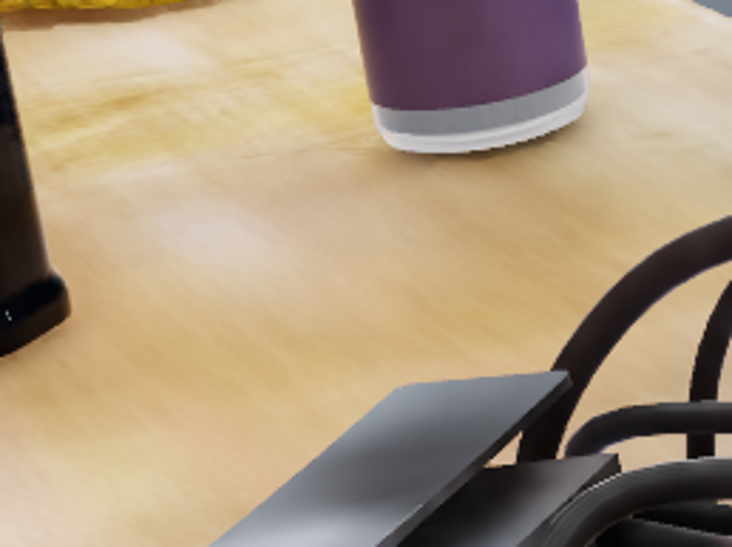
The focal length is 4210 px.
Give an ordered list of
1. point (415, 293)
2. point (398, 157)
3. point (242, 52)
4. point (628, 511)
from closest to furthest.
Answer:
point (628, 511)
point (415, 293)
point (398, 157)
point (242, 52)

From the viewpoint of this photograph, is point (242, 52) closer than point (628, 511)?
No

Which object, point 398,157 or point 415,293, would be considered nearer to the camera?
point 415,293

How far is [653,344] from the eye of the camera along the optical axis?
0.722 metres

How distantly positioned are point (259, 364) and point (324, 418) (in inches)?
1.54

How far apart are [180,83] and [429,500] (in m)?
0.534

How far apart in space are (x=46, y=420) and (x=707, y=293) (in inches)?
4.67

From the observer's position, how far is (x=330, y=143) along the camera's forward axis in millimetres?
895

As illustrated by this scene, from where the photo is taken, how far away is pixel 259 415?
72.2cm

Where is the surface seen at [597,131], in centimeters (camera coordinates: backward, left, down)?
(-86.6, -4.7, -2.9)

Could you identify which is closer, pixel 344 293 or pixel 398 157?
pixel 344 293

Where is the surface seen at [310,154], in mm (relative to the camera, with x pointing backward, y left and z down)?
(-888, 12, -25)

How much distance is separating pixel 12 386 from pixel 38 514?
0.246ft

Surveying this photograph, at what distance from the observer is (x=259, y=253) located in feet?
2.692

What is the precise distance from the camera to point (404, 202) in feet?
2.750

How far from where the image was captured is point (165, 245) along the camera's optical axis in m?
0.838

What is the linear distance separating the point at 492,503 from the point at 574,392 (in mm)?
45

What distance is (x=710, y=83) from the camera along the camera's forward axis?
88.8 cm

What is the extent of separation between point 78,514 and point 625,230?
0.490 feet

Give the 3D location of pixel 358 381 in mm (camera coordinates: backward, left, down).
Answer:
(-731, 1, 19)

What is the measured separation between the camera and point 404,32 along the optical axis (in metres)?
0.857

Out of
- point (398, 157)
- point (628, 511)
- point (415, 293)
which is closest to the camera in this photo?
point (628, 511)

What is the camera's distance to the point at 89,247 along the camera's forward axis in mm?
846
